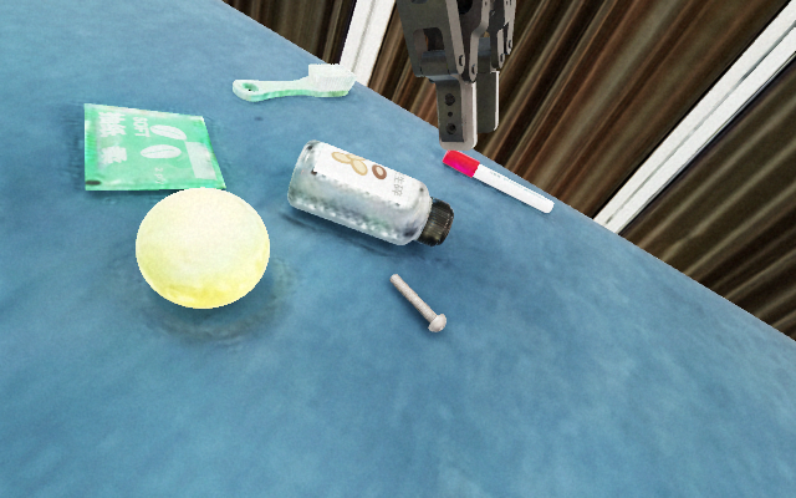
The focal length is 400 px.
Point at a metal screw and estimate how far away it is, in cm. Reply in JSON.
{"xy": [407, 290], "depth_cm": 29.7}
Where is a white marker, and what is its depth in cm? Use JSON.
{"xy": [501, 181], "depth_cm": 47.0}
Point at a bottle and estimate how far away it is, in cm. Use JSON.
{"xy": [355, 179], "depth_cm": 29.9}
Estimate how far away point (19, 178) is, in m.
0.25
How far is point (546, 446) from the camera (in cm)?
25.9
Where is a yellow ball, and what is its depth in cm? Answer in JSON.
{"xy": [219, 240], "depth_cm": 20.0}
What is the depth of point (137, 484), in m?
0.17
